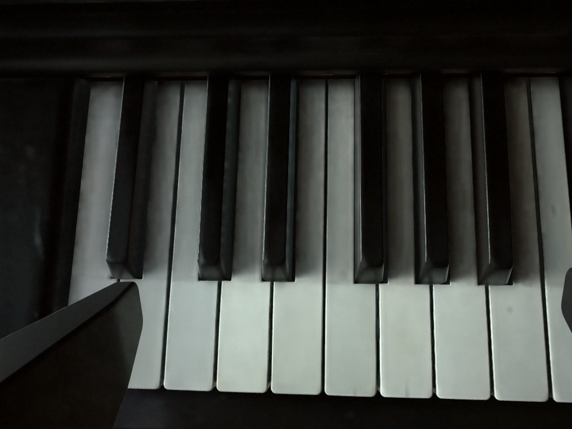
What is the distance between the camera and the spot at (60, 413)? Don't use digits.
seventy-nine millimetres
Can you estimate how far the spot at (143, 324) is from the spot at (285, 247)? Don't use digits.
seventy-three millimetres
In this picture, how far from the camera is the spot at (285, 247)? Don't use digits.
two hundred thirty-four millimetres
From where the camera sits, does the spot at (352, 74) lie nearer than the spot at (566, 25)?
no
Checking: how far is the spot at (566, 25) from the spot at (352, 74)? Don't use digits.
ninety-one millimetres
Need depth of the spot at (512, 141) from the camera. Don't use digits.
two hundred forty-eight millimetres
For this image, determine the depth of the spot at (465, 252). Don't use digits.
two hundred forty millimetres
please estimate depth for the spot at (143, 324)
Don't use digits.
two hundred forty-three millimetres
